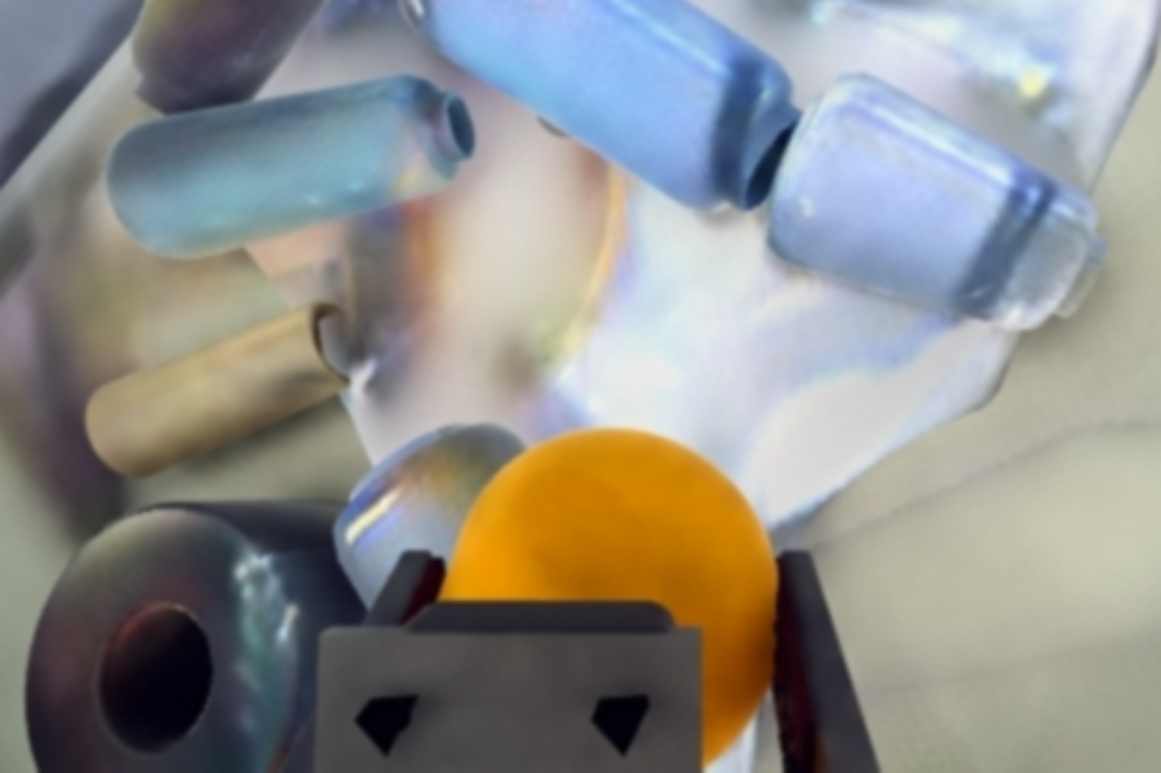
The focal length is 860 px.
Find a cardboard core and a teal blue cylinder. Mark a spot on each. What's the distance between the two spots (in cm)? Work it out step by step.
Cardboard core: at (269, 368), depth: about 26.1 cm
Teal blue cylinder: at (206, 163), depth: about 26.4 cm
Difference across the image: about 6.6 cm
Depth difference = 26.4 - 26.1 = 0.3 cm
Total distance = sqrt(difference across the image^2 + depth difference^2) = sqrt(6.6^2 + 0.3^2) = 6.6 cm
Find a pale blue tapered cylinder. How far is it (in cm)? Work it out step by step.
Location: (868, 158)
Edge pixels: (786, 147), (1084, 296)
Span in pixels = sqrt((1084 - 786)^2 + (296 - 147)^2) = 333 px
Actual span: about 8.0 cm
Depth = focal length * actual span / span in pixels = 860 * 8.0 / 333 = 20.7 cm
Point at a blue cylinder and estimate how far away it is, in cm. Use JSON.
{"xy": [612, 44], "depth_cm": 22.6}
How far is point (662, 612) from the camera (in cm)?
7.5
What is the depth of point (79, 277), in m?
0.329
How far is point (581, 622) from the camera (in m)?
0.070
